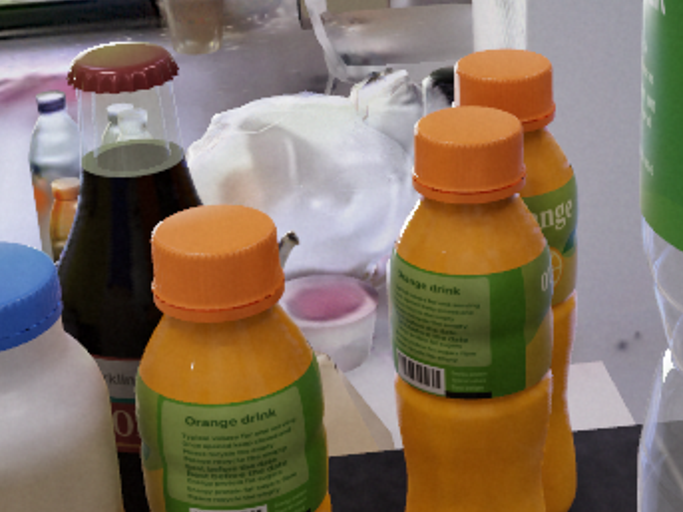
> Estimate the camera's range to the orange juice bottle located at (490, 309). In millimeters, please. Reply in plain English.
That's 425 mm.
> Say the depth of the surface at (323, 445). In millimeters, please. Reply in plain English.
The depth is 391 mm.
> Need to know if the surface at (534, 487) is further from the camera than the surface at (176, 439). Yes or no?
Yes.
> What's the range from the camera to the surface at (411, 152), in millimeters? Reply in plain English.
Roughly 1595 mm from the viewpoint.
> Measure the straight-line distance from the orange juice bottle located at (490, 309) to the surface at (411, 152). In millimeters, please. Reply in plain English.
approx 1177 mm
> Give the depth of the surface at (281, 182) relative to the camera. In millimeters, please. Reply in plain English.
Depth: 1560 mm.
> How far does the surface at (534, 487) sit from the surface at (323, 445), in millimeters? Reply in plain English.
Best guess: 98 mm.
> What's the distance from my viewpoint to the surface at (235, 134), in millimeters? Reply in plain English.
The camera is 1589 mm from the surface at (235, 134).
